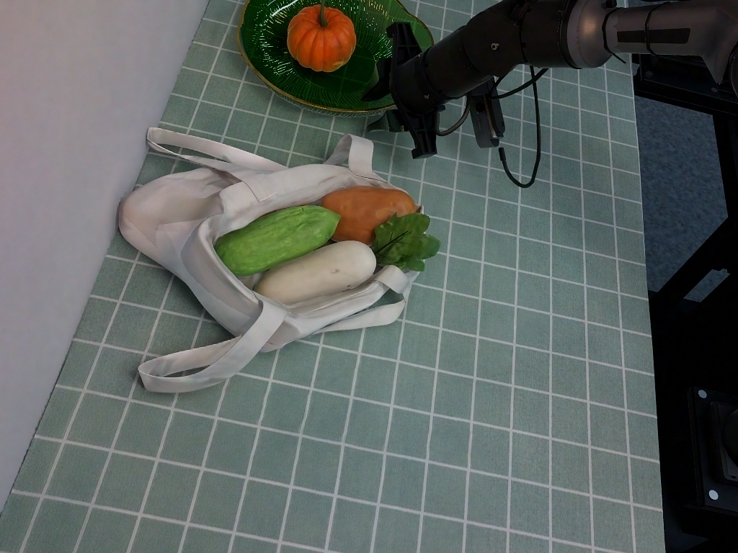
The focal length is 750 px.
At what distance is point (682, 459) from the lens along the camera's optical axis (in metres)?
1.273

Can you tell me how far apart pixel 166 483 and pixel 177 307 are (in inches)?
6.82

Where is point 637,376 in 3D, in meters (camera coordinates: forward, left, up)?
(0.776, -0.278, -0.104)

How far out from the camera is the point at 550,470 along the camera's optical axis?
0.701 m

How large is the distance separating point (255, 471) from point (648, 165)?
1.734 m

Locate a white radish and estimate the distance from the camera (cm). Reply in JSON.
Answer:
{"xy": [329, 276], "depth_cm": 70.2}

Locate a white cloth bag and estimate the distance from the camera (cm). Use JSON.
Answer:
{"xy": [160, 225], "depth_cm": 72.1}

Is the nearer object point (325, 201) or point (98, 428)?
point (98, 428)

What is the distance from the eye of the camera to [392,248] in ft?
2.357

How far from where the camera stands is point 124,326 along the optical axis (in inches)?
27.70

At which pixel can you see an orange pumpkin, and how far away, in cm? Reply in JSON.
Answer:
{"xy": [324, 27], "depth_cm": 91.0}

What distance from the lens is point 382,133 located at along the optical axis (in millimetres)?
902

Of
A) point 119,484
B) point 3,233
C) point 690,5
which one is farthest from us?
point 119,484

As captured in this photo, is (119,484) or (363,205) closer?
(119,484)

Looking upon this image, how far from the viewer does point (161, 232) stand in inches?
28.31

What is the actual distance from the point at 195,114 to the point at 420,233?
328mm

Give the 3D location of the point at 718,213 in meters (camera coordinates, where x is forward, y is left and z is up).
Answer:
(2.014, -0.942, 0.170)

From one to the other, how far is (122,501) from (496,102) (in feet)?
1.785

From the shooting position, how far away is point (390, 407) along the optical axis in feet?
2.320

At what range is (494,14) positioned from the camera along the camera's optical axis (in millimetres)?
643
